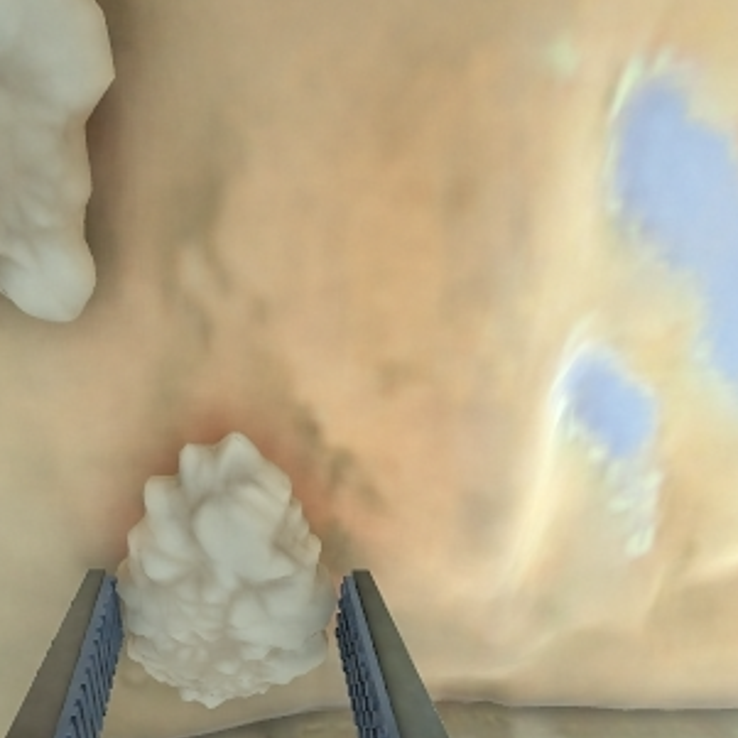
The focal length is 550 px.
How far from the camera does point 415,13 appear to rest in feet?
0.39

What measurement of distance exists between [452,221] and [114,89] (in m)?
0.07

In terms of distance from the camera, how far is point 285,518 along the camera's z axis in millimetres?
126

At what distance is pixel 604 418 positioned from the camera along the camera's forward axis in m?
0.19

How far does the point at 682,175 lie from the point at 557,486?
0.260 feet

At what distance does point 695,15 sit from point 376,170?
0.244 ft

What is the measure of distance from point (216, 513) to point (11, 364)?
61mm

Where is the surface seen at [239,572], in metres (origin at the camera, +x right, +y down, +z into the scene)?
(-0.032, 0.049, 0.120)

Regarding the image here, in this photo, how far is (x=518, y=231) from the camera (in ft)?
0.38

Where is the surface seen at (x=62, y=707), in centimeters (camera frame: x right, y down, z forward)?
(-6.0, 6.7, 8.6)

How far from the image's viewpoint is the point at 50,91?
0.08 meters

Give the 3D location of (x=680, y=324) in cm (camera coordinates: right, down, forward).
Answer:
(7.6, -0.6, 17.9)

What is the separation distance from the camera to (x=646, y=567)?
20.3 cm

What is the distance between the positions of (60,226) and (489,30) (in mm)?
82

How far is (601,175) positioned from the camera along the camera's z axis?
0.15 metres

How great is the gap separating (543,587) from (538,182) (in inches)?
4.63

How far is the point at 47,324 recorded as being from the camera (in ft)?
0.39

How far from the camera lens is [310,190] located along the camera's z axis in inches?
4.85
